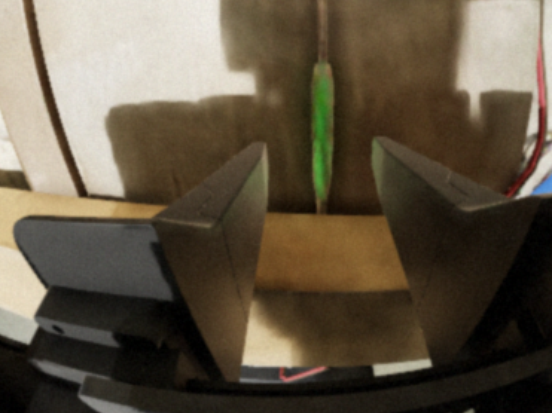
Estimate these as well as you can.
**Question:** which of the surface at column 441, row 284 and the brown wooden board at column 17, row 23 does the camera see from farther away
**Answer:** It would be the brown wooden board at column 17, row 23.

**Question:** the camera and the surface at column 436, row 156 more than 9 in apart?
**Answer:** Nope.

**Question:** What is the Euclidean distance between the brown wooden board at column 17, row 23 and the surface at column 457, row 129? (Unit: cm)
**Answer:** Best guess: 19 cm.

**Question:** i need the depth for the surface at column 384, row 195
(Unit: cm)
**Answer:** I'd say 10 cm.

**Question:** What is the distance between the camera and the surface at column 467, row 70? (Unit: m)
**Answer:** Close to 0.11 m.

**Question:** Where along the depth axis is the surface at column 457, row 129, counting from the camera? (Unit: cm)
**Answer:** 12 cm or so.

